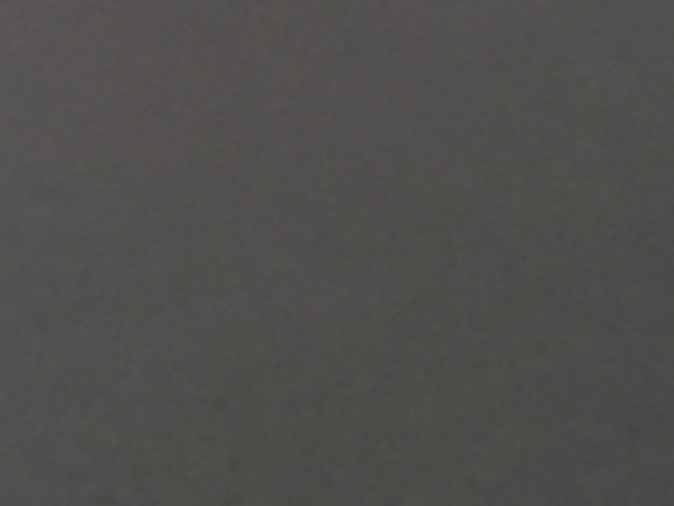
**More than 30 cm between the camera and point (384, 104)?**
Yep.

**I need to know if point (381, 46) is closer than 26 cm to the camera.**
Nope.

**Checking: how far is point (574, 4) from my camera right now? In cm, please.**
63.4 cm, roughly.

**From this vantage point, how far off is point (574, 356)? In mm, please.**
507 mm, roughly.

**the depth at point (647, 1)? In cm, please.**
Roughly 63.2 cm from the viewpoint.

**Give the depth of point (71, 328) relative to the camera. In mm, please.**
Looks like 531 mm.

